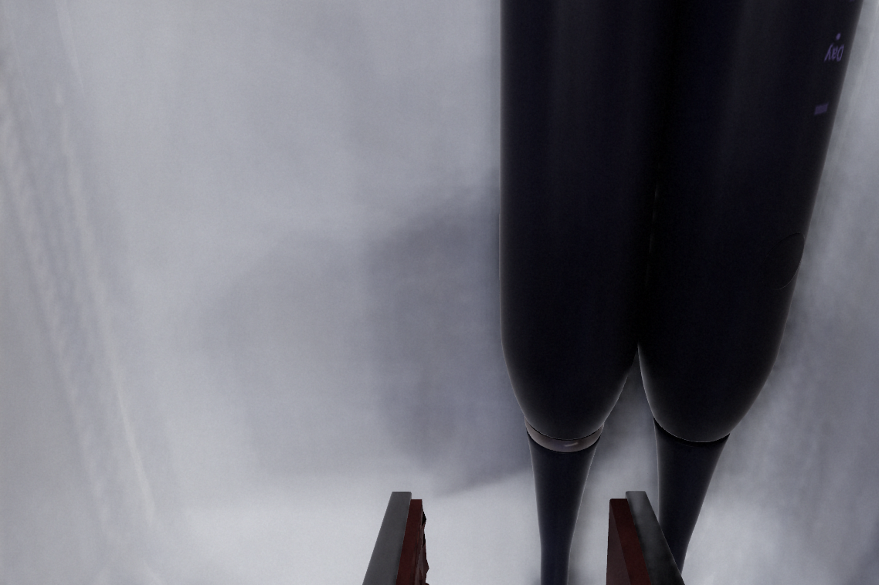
Query: how much left or right till im lined up with pixel column 79, row 392
In mm, please.
Result: 82 mm left
Query: What's the hand-relative offset to pixel column 133, row 224, in mm?
Result: 68 mm left, 57 mm up and 12 mm forward
Query: What is the separation between the fingertips and pixel column 339, row 537, in mm?
Result: About 53 mm
Query: Check the wrist cam and decide if the hand goes up or down to aim at pixel column 79, row 392.
Result: Up
